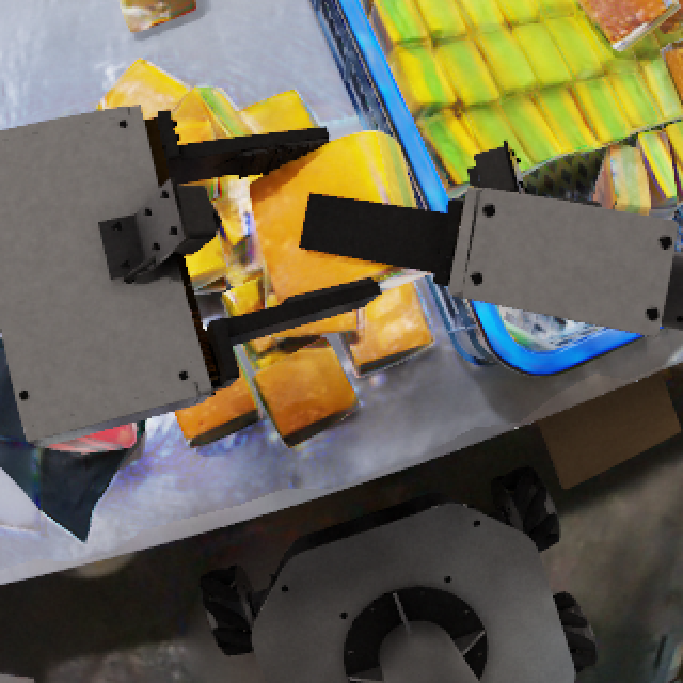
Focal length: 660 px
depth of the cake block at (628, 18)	0.539 m.
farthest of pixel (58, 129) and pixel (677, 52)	Pixel (677, 52).
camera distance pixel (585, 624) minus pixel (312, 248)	0.863 m.
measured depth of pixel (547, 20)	0.577 m.
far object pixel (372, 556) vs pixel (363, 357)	Pixel (372, 556).
